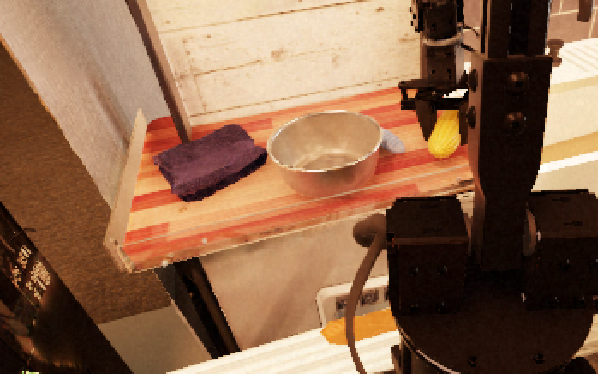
Q: Say the depth of the silver metal pan seen at (317, 156). Report lengths in millimetres. Return JSON.
A: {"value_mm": 519}
Q: does the spot at (564, 357) sit further than 400 millimetres away from the lens
Return JSON.
A: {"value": false}
Q: Is the spot at (84, 54) out past 1000 millimetres from the camera? Return JSON.
A: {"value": false}
Q: The spot at (120, 294) and the spot at (530, 175): which one is nearer to the camera? Return JSON.
A: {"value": "spot at (530, 175)"}
Q: Compute the depth of the spot at (475, 114) in camera coordinates. Report lengths in millimetres. Return JSON.
A: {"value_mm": 168}
